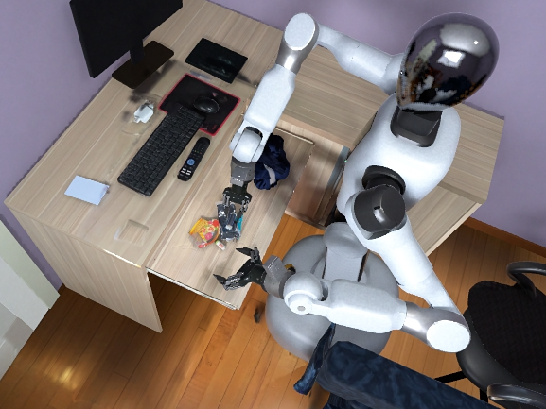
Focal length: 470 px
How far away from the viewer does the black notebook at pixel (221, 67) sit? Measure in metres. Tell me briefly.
Approximately 1.86 m.
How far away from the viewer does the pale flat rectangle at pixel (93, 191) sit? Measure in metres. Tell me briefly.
Approximately 1.53 m.
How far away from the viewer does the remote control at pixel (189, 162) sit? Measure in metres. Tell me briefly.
Approximately 1.62 m.
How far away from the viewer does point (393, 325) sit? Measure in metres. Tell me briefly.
Approximately 1.12 m.
